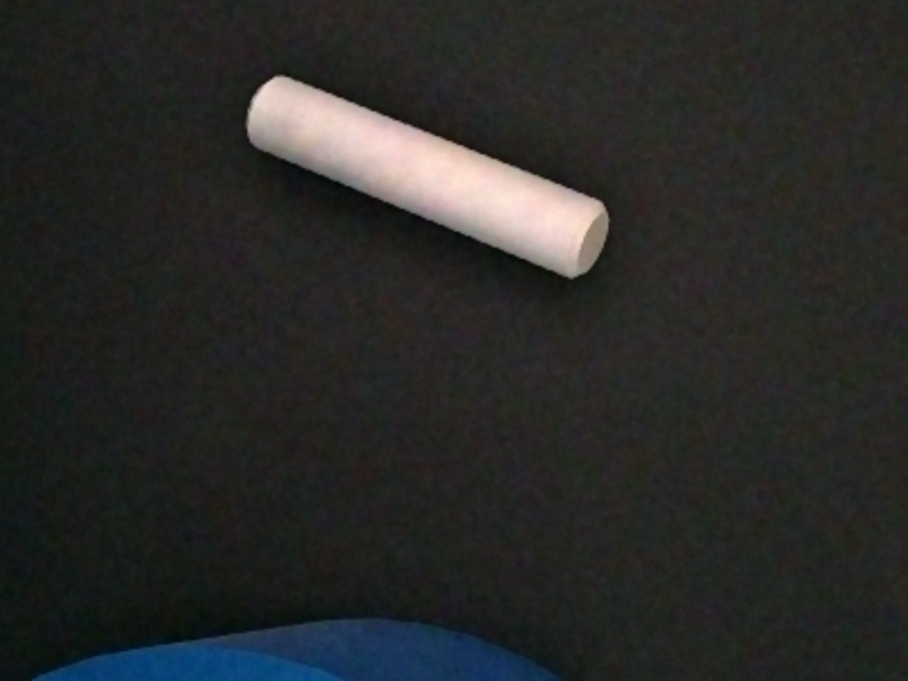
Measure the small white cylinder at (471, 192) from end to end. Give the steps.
True size ≈ 4.9 cm
Opposite edges: (252, 101), (603, 247)
Size in pixels = √((603 - 252)² + (247 - 101)²) = 380 px
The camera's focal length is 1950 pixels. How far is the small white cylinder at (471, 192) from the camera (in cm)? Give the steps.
Depth = focal length · true size / size in pixels = 1950 · 4.9 / 380 = 25.1 cm
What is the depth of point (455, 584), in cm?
24.3
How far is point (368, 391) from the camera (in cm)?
25.0
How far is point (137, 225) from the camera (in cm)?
26.5
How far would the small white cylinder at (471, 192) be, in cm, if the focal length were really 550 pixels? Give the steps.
Depth = focal length · true size / size in pixels = 550 · 4.9 / 380 = 7.1 cm
